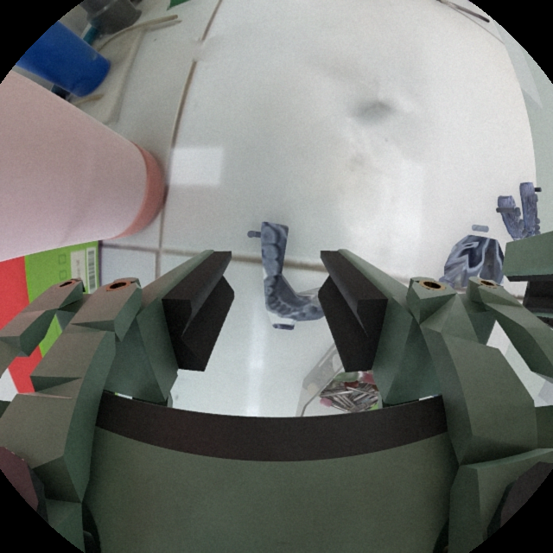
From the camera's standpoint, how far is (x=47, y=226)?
0.204 feet

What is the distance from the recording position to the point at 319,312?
0.15 metres

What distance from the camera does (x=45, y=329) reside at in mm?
27

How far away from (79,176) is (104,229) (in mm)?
47

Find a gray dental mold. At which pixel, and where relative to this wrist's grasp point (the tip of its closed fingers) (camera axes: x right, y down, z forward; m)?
(272, 240), offset (-0.002, -0.022, 0.045)

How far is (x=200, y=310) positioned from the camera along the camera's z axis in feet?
0.22

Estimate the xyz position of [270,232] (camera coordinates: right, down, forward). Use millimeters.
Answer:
(-4, -28, 144)

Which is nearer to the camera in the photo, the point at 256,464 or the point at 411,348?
the point at 256,464

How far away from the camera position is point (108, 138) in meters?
0.08

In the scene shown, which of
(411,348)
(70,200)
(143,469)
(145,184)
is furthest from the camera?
(145,184)

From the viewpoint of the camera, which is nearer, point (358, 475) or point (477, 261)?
point (358, 475)

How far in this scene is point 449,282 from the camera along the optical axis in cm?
14.7

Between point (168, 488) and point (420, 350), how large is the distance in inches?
1.84

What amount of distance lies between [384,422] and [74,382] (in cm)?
3.2

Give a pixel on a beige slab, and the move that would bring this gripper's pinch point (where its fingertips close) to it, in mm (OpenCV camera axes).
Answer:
(116, 81), offset (-149, -181, 24)

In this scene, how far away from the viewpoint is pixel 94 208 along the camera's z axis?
3.47 inches

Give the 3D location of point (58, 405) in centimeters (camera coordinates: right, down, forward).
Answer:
(-2.0, 1.2, 1.2)

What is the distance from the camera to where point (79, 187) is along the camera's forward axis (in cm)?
7.1
